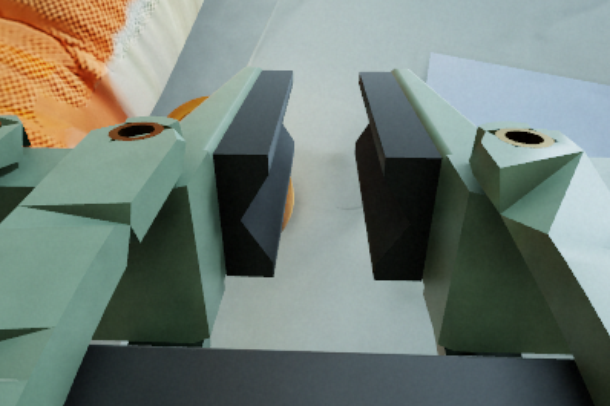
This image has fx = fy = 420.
if the hand moves 40 cm straight ahead, does it still fall short of the spot at x=319, y=157

No.

Where's the spot at x=296, y=198 relative to you, gripper frame, all three ways?

2.5 cm left / 16.8 cm down / 24.8 cm forward.

I need the distance between the fingertips and the spot at x=402, y=40.

38.0 cm.

How much up-down offset separates the spot at x=319, y=157 from the TCP's approach line in the tool frame?

13.8 cm down.

